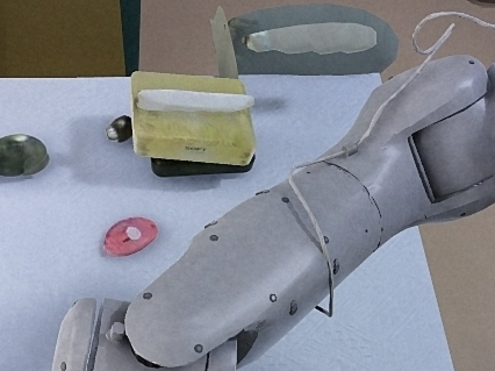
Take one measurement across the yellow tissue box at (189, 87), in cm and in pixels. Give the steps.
Physical size ≈ 12.3 cm
Edges: (130, 91), (243, 84)
Size in the image = sqrt((243 - 130)^2 + (91 - 84)^2) = 113 px
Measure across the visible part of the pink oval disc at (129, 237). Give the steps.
Physical size ≈ 5.3 cm
Edges: (106, 237), (156, 237)
Size in the image = 156 - 106 = 50 px
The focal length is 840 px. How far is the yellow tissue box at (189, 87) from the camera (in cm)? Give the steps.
Depth = focal length * physical size / size in the image = 840 * 12.3 / 113 = 91.4 cm
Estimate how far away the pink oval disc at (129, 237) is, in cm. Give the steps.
Depth = focal length * physical size / size in the image = 840 * 5.3 / 50 = 89.0 cm
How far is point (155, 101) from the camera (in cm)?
86.0
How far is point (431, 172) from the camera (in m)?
0.647
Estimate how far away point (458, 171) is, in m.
0.645
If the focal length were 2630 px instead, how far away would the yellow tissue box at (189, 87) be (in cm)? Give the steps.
Depth = focal length * physical size / size in the image = 2630 * 12.3 / 113 = 286.3 cm
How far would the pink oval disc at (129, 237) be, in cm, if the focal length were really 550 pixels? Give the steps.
Depth = focal length * physical size / size in the image = 550 * 5.3 / 50 = 58.3 cm
